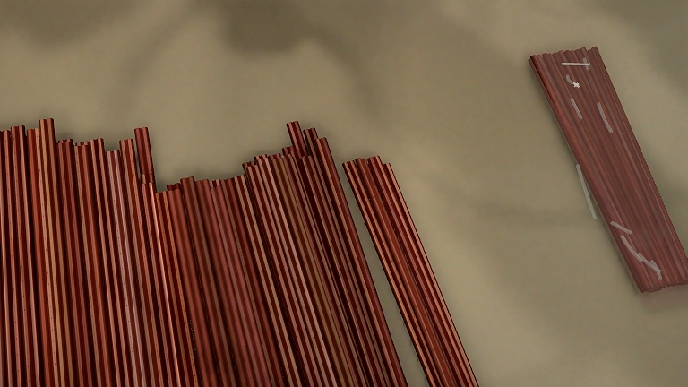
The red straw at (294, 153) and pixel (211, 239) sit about 5.6 centimetres from each other.
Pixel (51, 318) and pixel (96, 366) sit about 2.7 centimetres from each other.
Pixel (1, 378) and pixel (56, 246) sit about 5.1 centimetres from each other.
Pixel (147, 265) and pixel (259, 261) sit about 4.4 centimetres from each other.
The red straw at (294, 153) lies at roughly 29.9 centimetres from the camera.
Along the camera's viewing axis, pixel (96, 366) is 24.3 centimetres out.
